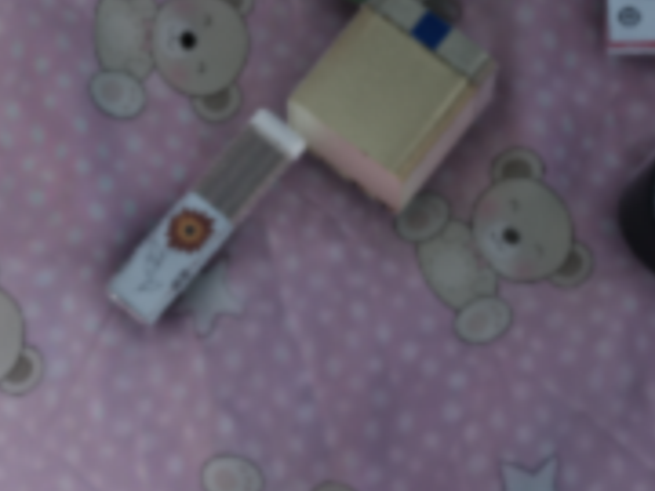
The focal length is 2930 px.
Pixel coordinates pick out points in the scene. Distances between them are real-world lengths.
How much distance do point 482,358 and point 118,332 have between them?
4.79 inches

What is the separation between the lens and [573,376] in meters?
0.97

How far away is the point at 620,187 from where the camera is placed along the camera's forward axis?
992 millimetres

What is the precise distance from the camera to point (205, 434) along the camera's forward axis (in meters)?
0.96

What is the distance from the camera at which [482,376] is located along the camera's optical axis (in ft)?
3.20

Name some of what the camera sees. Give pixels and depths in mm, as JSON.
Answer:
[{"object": "square tin", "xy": [358, 100], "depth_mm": 947}, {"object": "clear plastic container", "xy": [249, 169], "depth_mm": 978}]

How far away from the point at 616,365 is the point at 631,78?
0.10 metres

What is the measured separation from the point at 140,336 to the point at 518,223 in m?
0.13

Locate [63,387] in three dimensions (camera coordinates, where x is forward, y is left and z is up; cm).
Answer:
(97.2, 8.8, -4.7)

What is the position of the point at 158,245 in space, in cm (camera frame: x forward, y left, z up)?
(97.1, 5.6, 0.0)

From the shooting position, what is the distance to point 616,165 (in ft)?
3.26

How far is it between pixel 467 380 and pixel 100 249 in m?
0.13

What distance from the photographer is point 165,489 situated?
0.96 metres

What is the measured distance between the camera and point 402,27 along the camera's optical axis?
953 millimetres

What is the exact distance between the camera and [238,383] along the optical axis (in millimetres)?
968
